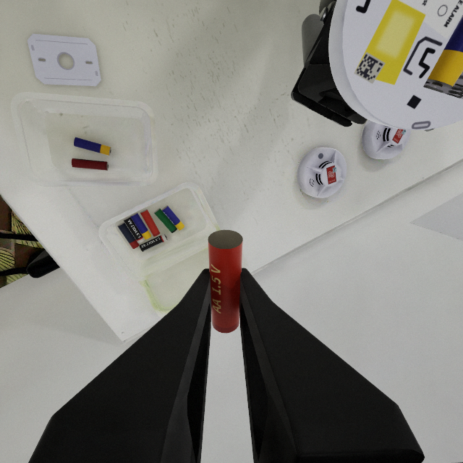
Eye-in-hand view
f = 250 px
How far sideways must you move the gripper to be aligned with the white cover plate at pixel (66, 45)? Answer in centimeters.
21.1 centimeters left

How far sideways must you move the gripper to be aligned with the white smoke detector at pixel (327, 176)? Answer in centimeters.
19.3 centimeters right

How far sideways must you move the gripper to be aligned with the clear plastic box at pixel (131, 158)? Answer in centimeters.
15.0 centimeters left

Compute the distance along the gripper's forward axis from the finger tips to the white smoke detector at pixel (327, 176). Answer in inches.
14.2 inches

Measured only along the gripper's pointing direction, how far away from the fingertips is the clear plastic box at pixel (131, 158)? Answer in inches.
13.0 inches

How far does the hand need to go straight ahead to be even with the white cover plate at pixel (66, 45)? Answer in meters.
0.347 meters

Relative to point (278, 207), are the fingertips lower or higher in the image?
lower

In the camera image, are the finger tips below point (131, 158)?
yes

